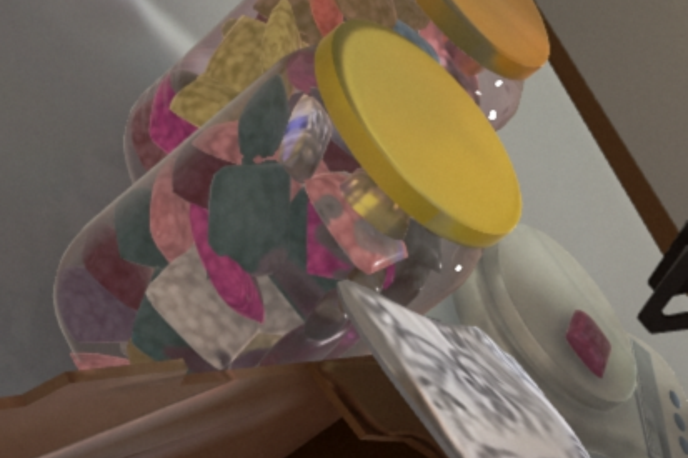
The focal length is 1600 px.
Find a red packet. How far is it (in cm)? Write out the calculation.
Pixel: (597, 347)
Endpoints: (571, 320), (606, 364)
Apparent span = sqrt((606 - 571)^2 + (364 - 320)^2) = 56 px
True span ≈ 3.5 cm
Depth = focal length * true span / apparent span = 1600 * 3.5 / 56 = 100.0 cm
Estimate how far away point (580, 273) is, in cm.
110.0
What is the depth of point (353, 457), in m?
0.68
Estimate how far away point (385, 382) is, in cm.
61.4
